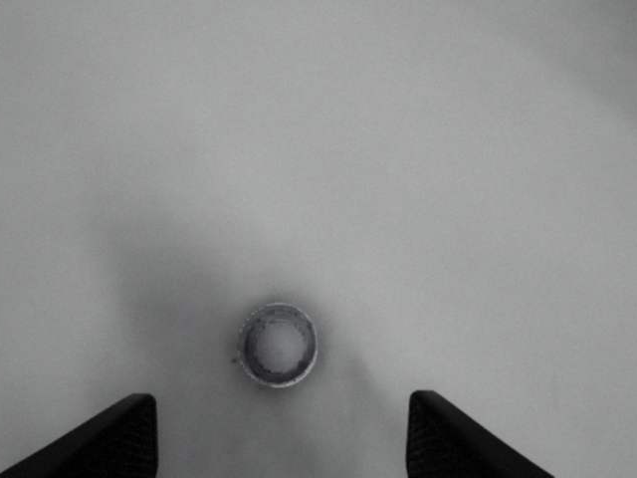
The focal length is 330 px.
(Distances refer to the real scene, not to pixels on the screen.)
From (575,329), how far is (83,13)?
36.1 cm

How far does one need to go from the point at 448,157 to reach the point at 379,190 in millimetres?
46

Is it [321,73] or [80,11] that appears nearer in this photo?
[321,73]

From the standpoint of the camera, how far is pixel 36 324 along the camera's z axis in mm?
137

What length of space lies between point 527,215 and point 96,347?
20.8 cm

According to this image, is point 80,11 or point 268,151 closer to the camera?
point 268,151

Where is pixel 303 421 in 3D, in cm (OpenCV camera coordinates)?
(-0.6, 6.9, 12.5)

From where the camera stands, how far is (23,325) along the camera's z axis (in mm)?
137

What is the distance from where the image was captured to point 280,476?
117 millimetres

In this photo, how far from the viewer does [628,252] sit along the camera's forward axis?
6.43 inches

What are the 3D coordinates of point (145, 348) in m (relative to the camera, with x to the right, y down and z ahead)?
(-0.072, 0.045, 0.135)

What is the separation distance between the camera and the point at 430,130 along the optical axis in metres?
0.195

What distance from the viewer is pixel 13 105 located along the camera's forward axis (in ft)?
0.638

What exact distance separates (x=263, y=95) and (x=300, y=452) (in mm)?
189

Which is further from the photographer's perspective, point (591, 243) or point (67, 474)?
point (591, 243)

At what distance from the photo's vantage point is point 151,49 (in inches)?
8.73

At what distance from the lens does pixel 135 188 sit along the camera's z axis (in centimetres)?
17.0
